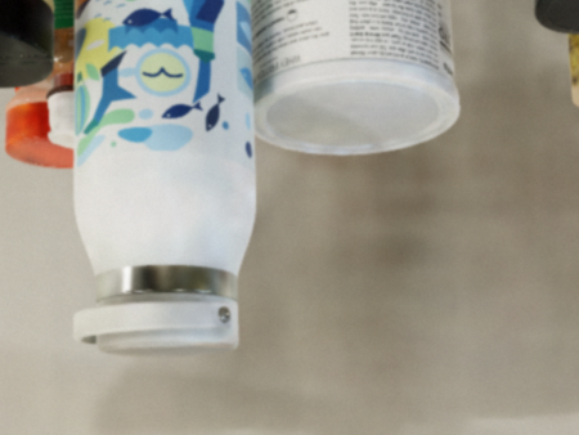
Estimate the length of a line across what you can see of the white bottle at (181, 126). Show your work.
True size ≈ 7.5 cm
Edge pixels: (73, 126), (254, 126)
Size in pixels = 254 − 73 = 181 px
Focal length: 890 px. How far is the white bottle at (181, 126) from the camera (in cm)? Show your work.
Distance = focal length × true size ÷ size in pixels = 890 × 7.5 ÷ 181 = 36.9 cm
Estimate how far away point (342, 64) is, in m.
0.38
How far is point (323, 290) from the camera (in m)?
0.67
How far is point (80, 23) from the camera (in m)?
0.37
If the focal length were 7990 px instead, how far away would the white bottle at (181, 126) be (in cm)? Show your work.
Distance = focal length × true size ÷ size in pixels = 7990 × 7.5 ÷ 181 = 331.1 cm
